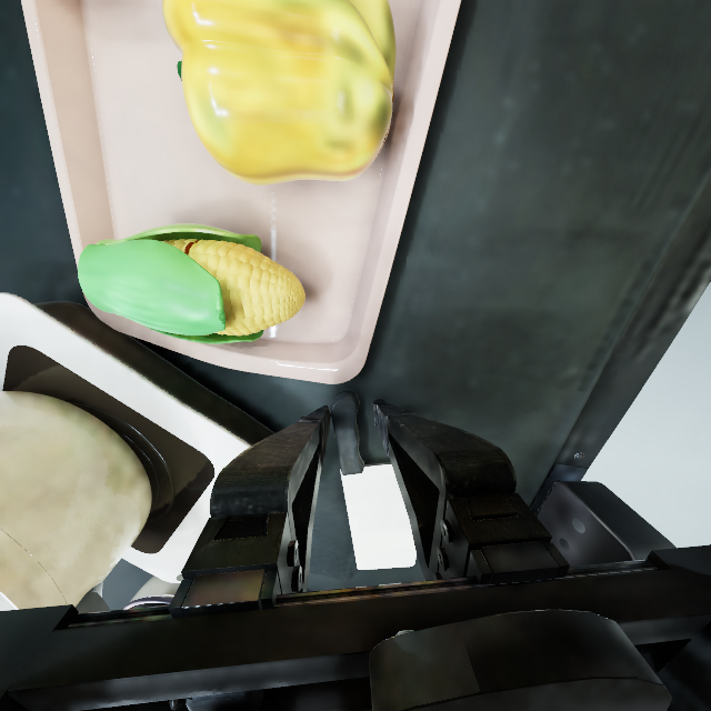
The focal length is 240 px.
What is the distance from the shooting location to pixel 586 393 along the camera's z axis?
0.414 feet

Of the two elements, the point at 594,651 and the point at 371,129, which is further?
the point at 371,129

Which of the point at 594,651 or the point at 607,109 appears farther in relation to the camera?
the point at 607,109

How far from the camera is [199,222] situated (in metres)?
0.12

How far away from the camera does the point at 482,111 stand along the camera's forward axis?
0.305ft

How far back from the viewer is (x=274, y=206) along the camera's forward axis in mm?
110

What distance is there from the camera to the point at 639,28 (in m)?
0.08

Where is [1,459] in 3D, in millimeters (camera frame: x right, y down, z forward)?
(-129, 38, 88)

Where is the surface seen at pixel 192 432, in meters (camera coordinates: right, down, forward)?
(-0.082, 0.039, 0.122)

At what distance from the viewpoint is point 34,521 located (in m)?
0.09

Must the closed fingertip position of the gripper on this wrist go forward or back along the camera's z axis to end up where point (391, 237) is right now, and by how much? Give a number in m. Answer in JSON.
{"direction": "back", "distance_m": 0.044}

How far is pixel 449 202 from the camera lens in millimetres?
104

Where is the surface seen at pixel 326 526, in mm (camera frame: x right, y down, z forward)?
(-23, 131, 186)

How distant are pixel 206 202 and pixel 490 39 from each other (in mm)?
127

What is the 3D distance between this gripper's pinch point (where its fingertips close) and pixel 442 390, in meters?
0.05

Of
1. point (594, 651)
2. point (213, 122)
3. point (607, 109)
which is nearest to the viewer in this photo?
point (594, 651)

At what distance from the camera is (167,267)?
0.08 metres

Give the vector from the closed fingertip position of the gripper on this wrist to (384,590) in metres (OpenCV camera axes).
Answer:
(0.009, 0.018, -0.093)

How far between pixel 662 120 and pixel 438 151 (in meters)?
0.08

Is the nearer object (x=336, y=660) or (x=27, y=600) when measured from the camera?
(x=336, y=660)

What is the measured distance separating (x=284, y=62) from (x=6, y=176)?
169 mm

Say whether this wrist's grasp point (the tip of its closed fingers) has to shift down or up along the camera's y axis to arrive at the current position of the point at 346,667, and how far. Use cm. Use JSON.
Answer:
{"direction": "down", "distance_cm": 2.3}

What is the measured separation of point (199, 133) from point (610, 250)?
0.16 meters

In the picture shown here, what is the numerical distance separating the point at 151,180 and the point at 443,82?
13.1cm

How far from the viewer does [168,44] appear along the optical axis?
3.70 inches

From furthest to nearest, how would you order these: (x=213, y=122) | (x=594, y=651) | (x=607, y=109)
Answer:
(x=607, y=109) → (x=213, y=122) → (x=594, y=651)

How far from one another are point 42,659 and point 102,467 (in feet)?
0.31
